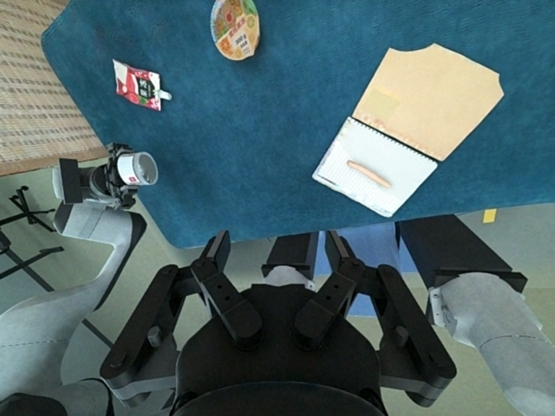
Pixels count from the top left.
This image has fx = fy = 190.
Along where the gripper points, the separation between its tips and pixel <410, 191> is 249 millimetres.
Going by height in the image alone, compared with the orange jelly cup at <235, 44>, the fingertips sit lower.
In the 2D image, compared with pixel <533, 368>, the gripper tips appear higher.
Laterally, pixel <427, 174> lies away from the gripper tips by 315 millimetres right.
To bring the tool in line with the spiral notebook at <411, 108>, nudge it right.
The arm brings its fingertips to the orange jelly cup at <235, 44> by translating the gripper 75 millimetres left, 216 millimetres up and 286 millimetres forward.
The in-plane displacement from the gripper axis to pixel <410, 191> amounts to 296 millimetres right and 52 millimetres down.
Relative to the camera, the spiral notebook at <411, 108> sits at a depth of 354 millimetres.
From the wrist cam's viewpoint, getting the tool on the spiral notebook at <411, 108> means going up.
